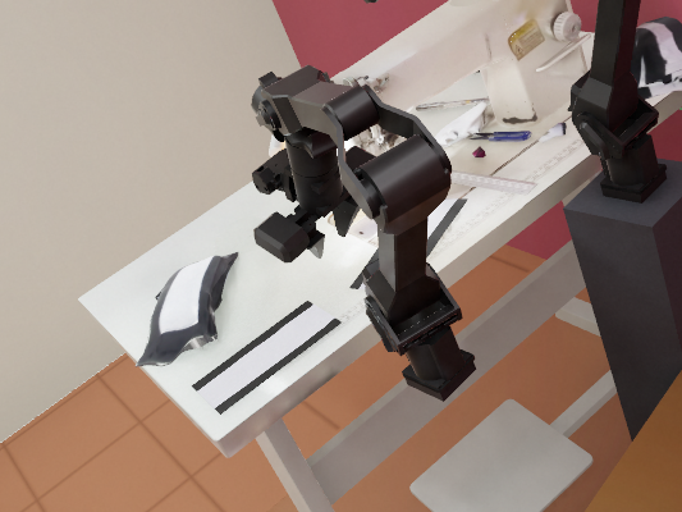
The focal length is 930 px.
<question>Find the depth of the blue thread snips at (520, 133). [centimeters] Number only.</question>
<answer>149</answer>
<question>If I'm looking through this camera, how far away is the ruler at (458, 178) (centimeters)? Number only.</question>
<answer>146</answer>
<question>From the camera, how far is the point at (628, 237) (centimeters)? Number only.</question>
<answer>123</answer>
<question>How far from the camera would you say the point at (645, 237) is (centimeters)? Number only.</question>
<answer>121</answer>
<question>For my depth test, please say which of the point at (266, 374) and the point at (650, 68) is the farther object.</question>
<answer>point at (650, 68)</answer>
<question>So how far away from us is the point at (584, 201) in this picture (centimeters)? Number only.</question>
<answer>129</answer>
